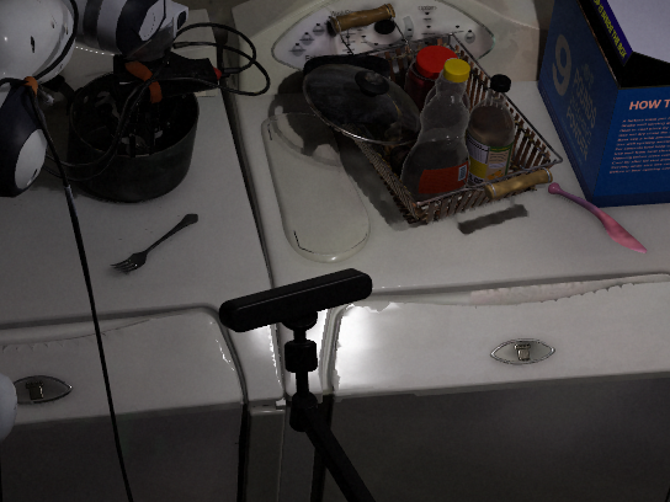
- Distance of the blue cardboard box at x=648, y=129 relative to the point at x=26, y=343? [cm] A rough figure will do. Format: JSON
- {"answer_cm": 94}
- What's the depth to the basket at x=536, y=172? [cm] A rough figure will do. Format: JSON
- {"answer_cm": 256}
- Along the viewing direction, how far away is the pink utensil at x=632, y=244? [cm] A rough figure will do. Format: JSON
- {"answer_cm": 267}
- How far away does the glass pot lid at x=367, y=118 sit from the point where this was shot? [cm] A rough figure will do. Format: JSON
- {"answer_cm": 264}
- Kindly provide the distance between the glass pot lid at x=367, y=118 and the pink utensil at x=632, y=244. [cm] A rough figure will do. Format: JSON
- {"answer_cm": 43}
- Does the point at x=26, y=343 appear deeper in the image than the point at x=237, y=9? Format: JSON
- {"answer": false}
